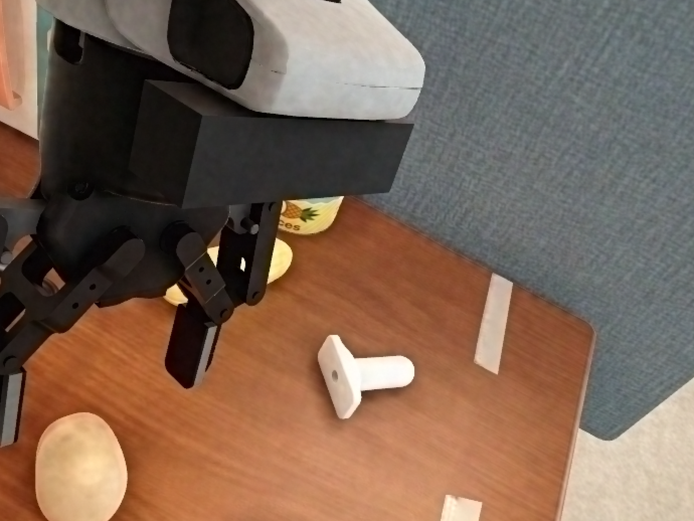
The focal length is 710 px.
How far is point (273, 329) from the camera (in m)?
0.45
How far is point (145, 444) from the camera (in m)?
0.38
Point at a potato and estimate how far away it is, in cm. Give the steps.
Pixel: (64, 475)
Endpoints: (35, 473), (126, 473)
Size in pixels = 126 − 35 = 91 px
Actual size ≈ 4.0 cm
Distance from the camera = focal length × actual size / size in pixels = 710 × 4.0 / 91 = 31.2 cm
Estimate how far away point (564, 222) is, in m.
0.49
